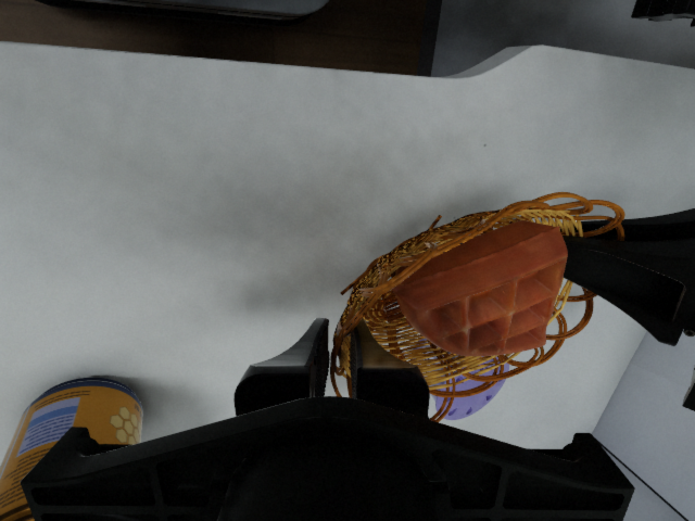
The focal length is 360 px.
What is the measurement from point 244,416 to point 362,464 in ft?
0.11

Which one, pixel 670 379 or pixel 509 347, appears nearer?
pixel 509 347

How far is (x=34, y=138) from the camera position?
16.4 centimetres

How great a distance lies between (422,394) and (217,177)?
15.9 cm

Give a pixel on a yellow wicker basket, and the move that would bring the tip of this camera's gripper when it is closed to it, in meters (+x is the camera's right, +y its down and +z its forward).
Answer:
(388, 265), offset (0.023, -0.037, -0.020)

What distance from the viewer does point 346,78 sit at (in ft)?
0.68

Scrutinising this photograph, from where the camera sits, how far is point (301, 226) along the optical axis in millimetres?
238

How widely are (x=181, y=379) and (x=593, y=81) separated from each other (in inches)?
15.21

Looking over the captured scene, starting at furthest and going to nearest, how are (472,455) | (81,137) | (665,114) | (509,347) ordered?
(665,114)
(509,347)
(81,137)
(472,455)

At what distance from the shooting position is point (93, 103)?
167mm

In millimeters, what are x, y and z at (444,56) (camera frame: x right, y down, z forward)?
(242, -508, 897)

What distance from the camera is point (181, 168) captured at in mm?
194

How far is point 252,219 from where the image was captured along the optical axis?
0.22 m

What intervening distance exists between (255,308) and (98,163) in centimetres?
12.5

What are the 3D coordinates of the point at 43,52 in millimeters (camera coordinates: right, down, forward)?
(-129, -89, 153)

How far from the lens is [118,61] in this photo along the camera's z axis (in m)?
0.16

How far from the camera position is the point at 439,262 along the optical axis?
178mm

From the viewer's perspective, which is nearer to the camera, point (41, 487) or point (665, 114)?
point (41, 487)
